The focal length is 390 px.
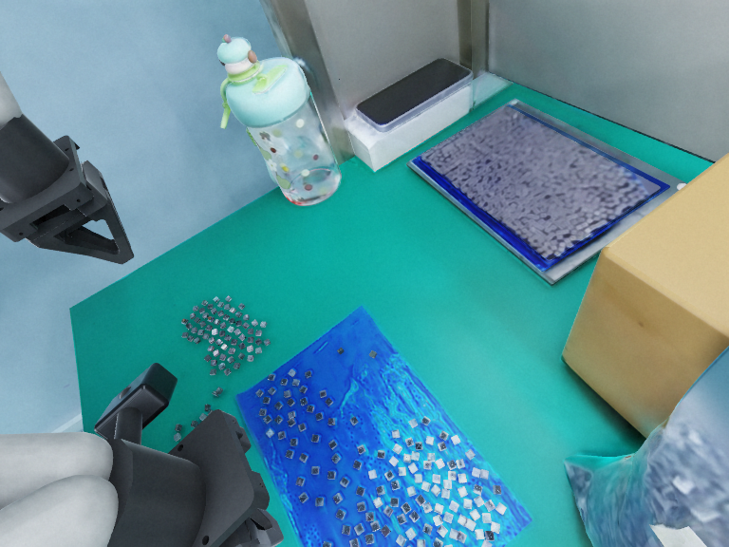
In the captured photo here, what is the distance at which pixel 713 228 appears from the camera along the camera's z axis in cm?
20.6

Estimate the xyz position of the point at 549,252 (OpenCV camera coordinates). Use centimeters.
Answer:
(18.2, -2.1, 38.2)

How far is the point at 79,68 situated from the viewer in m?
0.640

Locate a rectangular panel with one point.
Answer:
[582, 198]

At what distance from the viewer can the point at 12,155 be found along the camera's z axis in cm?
27.4

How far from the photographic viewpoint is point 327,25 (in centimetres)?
46.9

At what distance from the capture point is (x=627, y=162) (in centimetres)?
43.2

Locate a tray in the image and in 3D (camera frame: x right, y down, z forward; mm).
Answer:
(582, 253), at (214, -20, 381)

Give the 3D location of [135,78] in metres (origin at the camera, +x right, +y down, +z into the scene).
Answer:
(-0.406, -0.345, 0.687)

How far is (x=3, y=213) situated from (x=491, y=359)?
0.405m

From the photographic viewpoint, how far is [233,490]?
19.6 cm

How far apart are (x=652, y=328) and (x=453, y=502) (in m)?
0.183

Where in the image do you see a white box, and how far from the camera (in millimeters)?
(378, 154), 520 millimeters

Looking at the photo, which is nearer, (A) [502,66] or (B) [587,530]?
(B) [587,530]

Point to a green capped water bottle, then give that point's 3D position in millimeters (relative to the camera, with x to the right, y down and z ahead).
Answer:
(308, 154), at (-68, -143, 466)

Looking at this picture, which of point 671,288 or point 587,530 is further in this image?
point 587,530

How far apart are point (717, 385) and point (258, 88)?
419 mm

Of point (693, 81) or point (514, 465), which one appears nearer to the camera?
point (514, 465)

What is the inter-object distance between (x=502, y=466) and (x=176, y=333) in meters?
0.369

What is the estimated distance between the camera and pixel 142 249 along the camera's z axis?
0.888 m

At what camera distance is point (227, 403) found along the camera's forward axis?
38.4 centimetres

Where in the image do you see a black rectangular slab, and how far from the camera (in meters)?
(447,79), 0.529 meters
